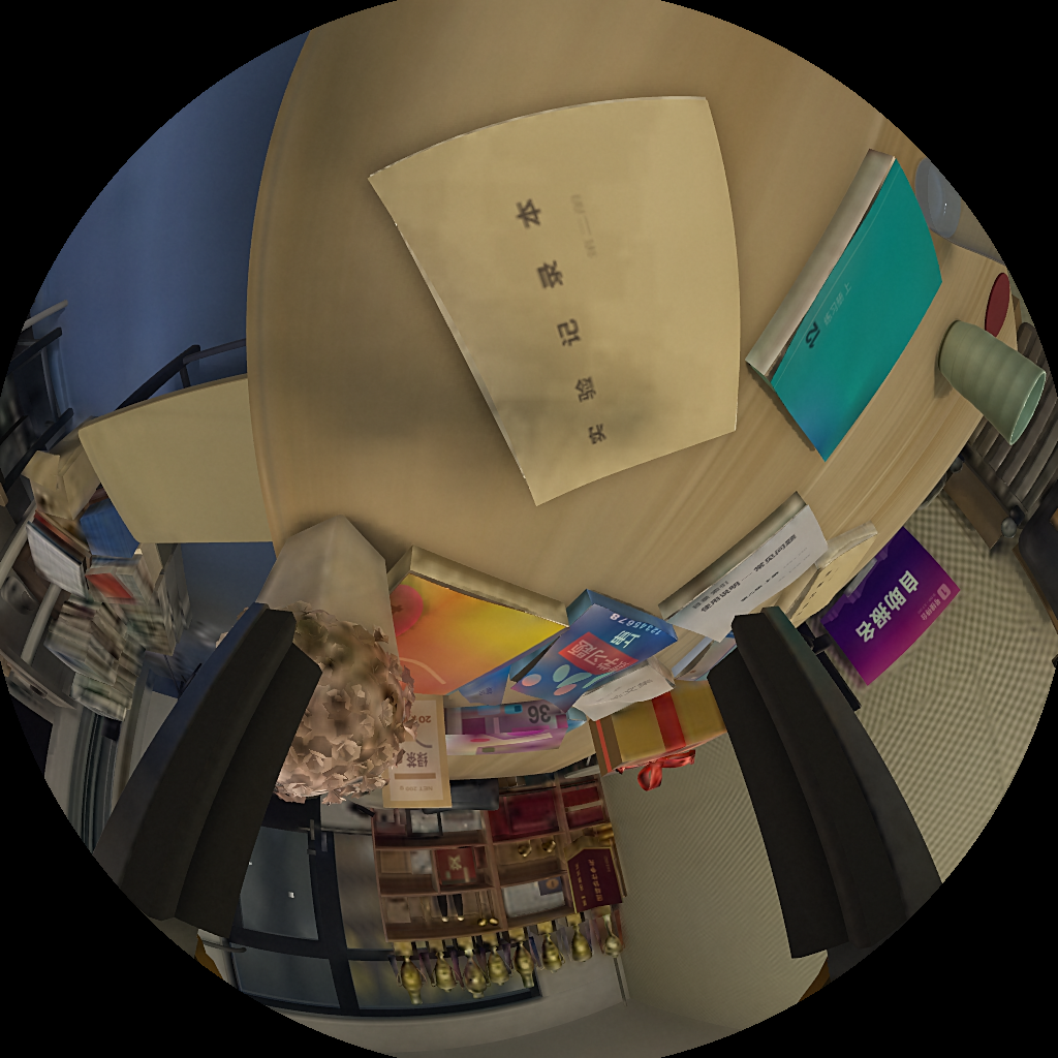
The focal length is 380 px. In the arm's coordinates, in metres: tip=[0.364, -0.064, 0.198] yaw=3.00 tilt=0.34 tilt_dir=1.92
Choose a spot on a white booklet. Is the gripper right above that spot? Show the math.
White booklet: at (796, 537)
Spot straight below the gripper: (480, 388)
Error right in the picture ≈ 0.290 m
Error up in the picture ≈ -0.153 m
Picture right, in the arm's axes = (cos(yaw), sin(yaw)) = (cos(3.00), sin(3.00)) = (-0.990, 0.141)
Picture up, in the arm's axes = (-sin(yaw), cos(yaw)) = (-0.141, -0.990)
Move = error right · picture right + error up · picture up = 0.290 · (-0.990, 0.141) + (-0.153) · (-0.141, -0.990) = (-0.266, 0.192) m
New position = tip + move = (0.364, -0.064) + (-0.266, 0.192) = (0.098, 0.128) m
Distance to move = √((-0.266)² + 0.192²) = 0.328 m
Lined up (within 0.02 m)? 0.328 ≥ 0.02, so no
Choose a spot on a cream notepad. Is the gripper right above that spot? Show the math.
Cream notepad: at (592, 244)
Spot straight below the gripper: (480, 388)
Error right in the picture ≈ 0.048 m
Error up in the picture ≈ 0.066 m
Picture right, in the arm's axes = (cos(yaw), sin(yaw)) = (cos(3.00), sin(3.00)) = (-0.990, 0.141)
Picture up, in the arm's axes = (-sin(yaw), cos(yaw)) = (-0.141, -0.990)
Move = error right · picture right + error up · picture up = 0.048 · (-0.990, 0.141) + 0.066 · (-0.141, -0.990) = (-0.057, -0.059) m
New position = tip + move = (0.364, -0.064) + (-0.057, -0.059) = (0.307, -0.123) m
Distance to move = √((-0.057)² + (-0.059)²) = 0.082 m
Lined up (within 0.02 m)? 0.082 ≥ 0.02, so no
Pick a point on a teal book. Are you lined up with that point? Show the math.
Teal book: at (837, 348)
Spot straight below the gripper: (480, 388)
Error right in the picture ≈ 0.215 m
Error up in the picture ≈ 0.038 m
Picture right, in the arm's axes = (cos(yaw), sin(yaw)) = (cos(3.00), sin(3.00)) = (-0.990, 0.141)
Picture up, in the arm's axes = (-sin(yaw), cos(yaw)) = (-0.141, -0.990)
Move = error right · picture right + error up · picture up = 0.215 · (-0.990, 0.141) + 0.038 · (-0.141, -0.990) = (-0.218, -0.007) m
New position = tip + move = (0.364, -0.064) + (-0.218, -0.007) = (0.146, -0.071) m
Distance to move = √((-0.218)² + (-0.007)²) = 0.218 m
Lined up (within 0.02 m)? 0.218 ≥ 0.02, so no
